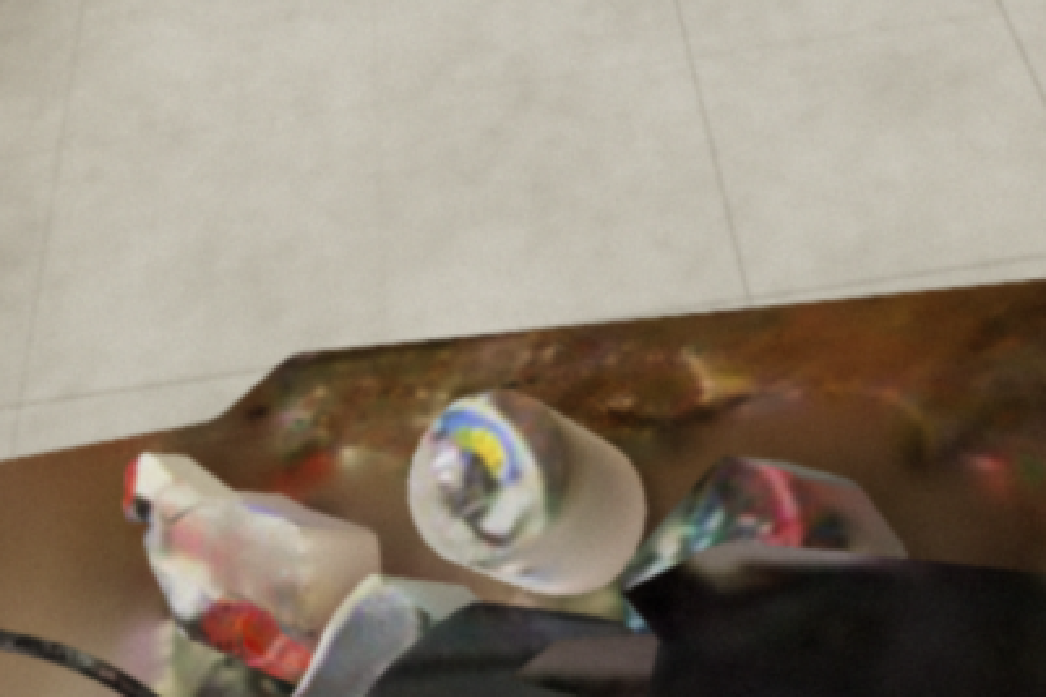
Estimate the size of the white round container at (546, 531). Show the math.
True size ≈ 9.0 cm
Opposite edges: (417, 449), (641, 539)
Size in pixels = √((641 - 417)² + (539 - 449)²) = 241 px
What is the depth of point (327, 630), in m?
0.518
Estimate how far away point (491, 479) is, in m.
0.522
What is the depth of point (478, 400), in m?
0.536
